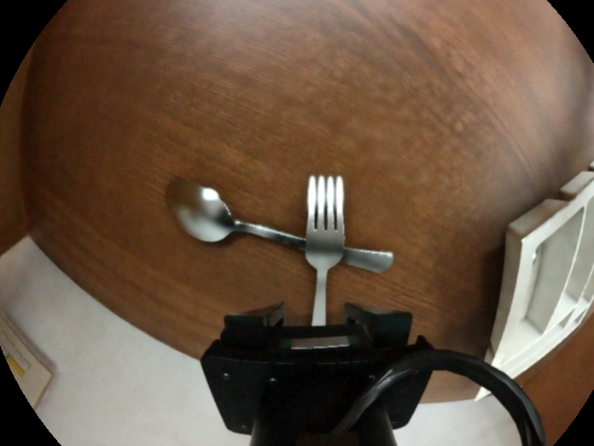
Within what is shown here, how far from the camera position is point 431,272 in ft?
0.58

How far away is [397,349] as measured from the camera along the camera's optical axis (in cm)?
7.7

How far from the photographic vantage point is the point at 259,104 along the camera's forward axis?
130mm

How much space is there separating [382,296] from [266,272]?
10.6 centimetres

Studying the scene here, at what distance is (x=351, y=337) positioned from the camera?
0.286 feet

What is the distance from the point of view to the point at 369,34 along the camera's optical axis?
105mm

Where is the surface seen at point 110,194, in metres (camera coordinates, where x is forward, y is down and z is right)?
(0.161, -0.027, -0.174)

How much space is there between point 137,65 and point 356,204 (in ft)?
0.66

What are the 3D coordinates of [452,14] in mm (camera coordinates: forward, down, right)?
(86, -155, 111)

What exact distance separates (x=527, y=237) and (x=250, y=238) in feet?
0.69

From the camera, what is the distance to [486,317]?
0.675 ft

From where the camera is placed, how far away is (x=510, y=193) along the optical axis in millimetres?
139

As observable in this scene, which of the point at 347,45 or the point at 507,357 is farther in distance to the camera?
the point at 507,357

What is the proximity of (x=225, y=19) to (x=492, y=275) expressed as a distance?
332 millimetres

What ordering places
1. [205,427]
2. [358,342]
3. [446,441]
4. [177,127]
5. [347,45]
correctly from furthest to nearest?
[446,441]
[205,427]
[177,127]
[347,45]
[358,342]

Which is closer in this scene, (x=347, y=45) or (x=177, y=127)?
(x=347, y=45)

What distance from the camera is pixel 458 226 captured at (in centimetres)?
15.7
